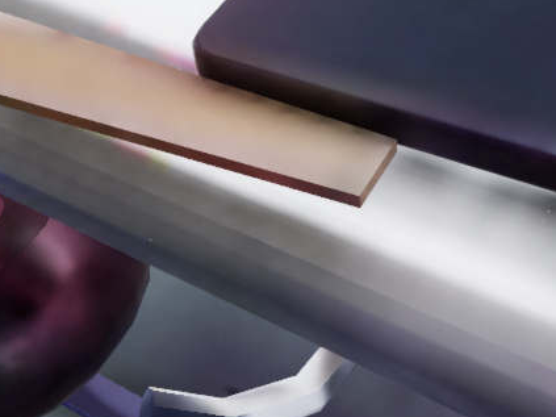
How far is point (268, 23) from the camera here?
0.18m

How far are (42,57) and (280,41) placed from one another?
47 millimetres

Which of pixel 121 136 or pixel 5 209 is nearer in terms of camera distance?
pixel 121 136

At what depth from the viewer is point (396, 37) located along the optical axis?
0.585 feet

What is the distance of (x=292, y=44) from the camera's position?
180 millimetres

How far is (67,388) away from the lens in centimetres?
32.5

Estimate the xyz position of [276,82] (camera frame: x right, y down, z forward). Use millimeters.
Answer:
(0, -22, 175)

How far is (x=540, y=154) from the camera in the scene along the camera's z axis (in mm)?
157

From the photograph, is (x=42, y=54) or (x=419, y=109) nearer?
(x=419, y=109)

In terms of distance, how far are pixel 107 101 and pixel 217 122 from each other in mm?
22

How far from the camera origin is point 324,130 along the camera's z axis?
17.2 cm

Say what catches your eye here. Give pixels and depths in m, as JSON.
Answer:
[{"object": "brown wooden strip", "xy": [69, 70], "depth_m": 0.190}]

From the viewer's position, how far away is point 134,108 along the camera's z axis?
0.592ft

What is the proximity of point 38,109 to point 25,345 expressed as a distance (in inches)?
5.13

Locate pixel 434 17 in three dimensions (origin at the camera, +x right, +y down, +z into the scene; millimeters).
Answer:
(28, -34, 181)

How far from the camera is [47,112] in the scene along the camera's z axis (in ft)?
0.60

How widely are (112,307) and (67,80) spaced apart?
5.65 inches

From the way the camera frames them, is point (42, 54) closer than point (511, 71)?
No
